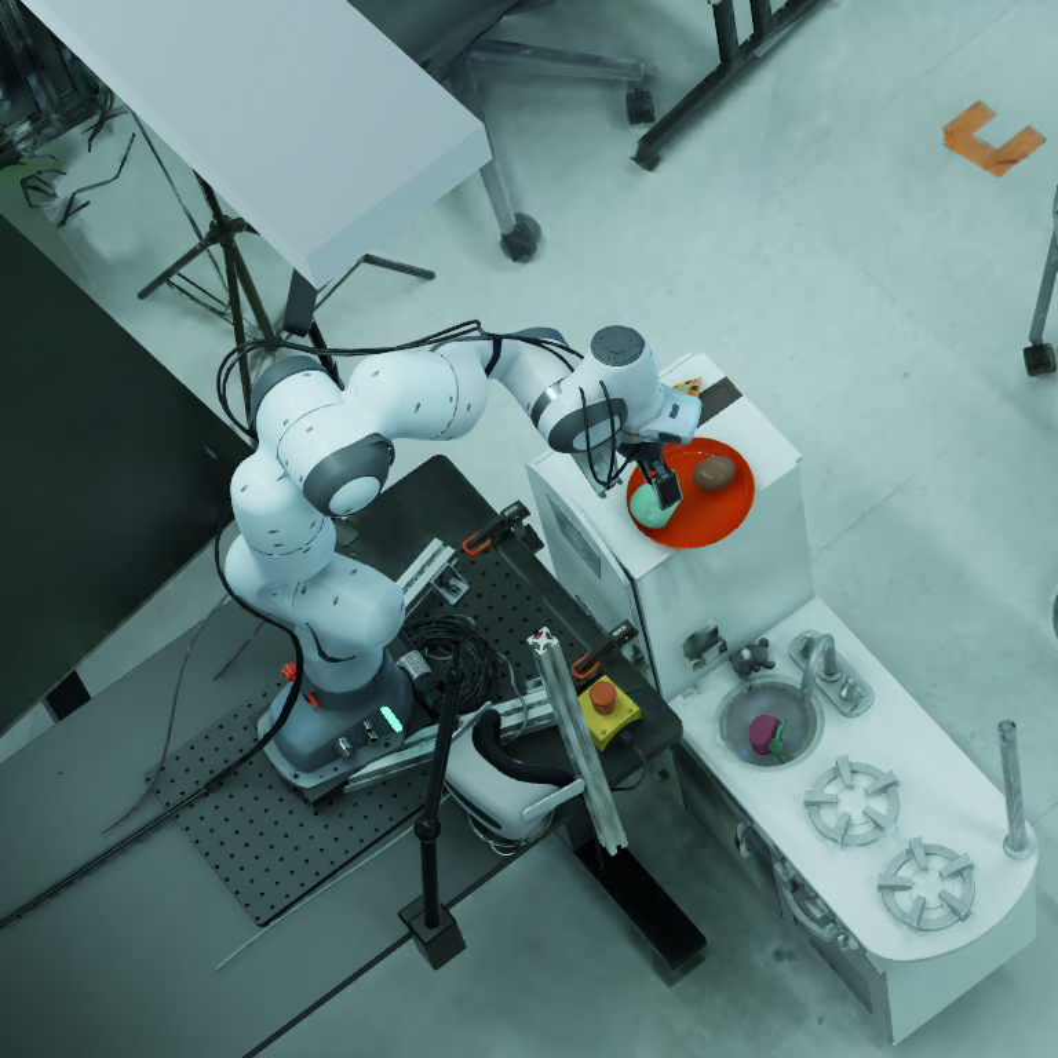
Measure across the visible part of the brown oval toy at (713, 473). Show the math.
Real size: about 5.9 cm
Endpoints: (693, 473), (735, 473)
Size in the image = 735 - 693 = 42 px
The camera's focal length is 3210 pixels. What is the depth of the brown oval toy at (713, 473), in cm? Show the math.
Distance = focal length * real size / size in the image = 3210 * 5.9 / 42 = 450.9 cm
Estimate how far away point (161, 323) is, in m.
5.827
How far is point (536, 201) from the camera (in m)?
5.842
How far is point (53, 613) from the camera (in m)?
4.711
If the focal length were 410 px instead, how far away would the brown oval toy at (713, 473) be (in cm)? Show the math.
Distance = focal length * real size / size in the image = 410 * 5.9 / 42 = 57.6 cm
